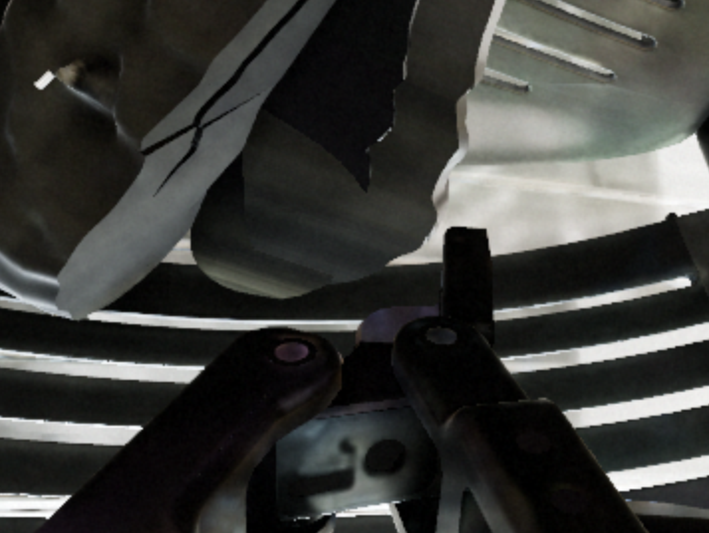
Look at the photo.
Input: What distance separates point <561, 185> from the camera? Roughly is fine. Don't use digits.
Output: Twenty-eight inches
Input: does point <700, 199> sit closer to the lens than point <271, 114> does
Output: No
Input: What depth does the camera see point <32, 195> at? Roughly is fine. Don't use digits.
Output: Eleven inches
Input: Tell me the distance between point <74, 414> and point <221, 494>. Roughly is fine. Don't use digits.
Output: Eleven inches
